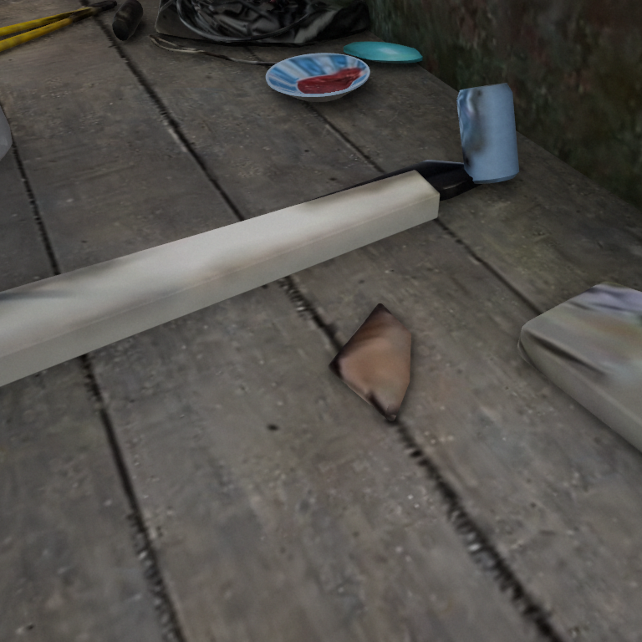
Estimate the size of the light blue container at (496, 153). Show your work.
Real size ≈ 7.9 cm
Edge pixels: (483, 86), (494, 182)
Size in the image = sqrt((494 - 483)^2 + (182 - 86)^2) = 97 px
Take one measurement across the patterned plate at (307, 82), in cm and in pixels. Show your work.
Real size ≈ 11.0 cm
Edge pixels: (265, 77), (368, 77)
Size in the image = 368 - 265 = 103 px
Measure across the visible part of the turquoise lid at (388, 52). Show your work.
Real size ≈ 9.2 cm
Edge pixels: (343, 48), (421, 55)
Size in the image = sqrt((421 - 343)^2 + (55 - 48)^2) = 78 px
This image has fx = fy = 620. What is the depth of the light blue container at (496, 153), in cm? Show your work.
Depth = focal length * real size / size in the image = 620 * 7.9 / 97 = 50.5 cm
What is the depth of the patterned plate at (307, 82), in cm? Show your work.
Depth = focal length * real size / size in the image = 620 * 11.0 / 103 = 66.2 cm
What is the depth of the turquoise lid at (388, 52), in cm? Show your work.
Depth = focal length * real size / size in the image = 620 * 9.2 / 78 = 73.1 cm
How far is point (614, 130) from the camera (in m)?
0.522
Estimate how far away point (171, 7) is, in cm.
75.6
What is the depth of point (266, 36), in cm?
72.2
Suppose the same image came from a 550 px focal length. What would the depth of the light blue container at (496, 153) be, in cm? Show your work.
Depth = focal length * real size / size in the image = 550 * 7.9 / 97 = 44.8 cm
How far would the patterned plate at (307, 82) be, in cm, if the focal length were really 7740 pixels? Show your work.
Depth = focal length * real size / size in the image = 7740 * 11.0 / 103 = 826.6 cm
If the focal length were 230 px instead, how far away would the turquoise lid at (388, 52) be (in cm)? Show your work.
Depth = focal length * real size / size in the image = 230 * 9.2 / 78 = 27.1 cm
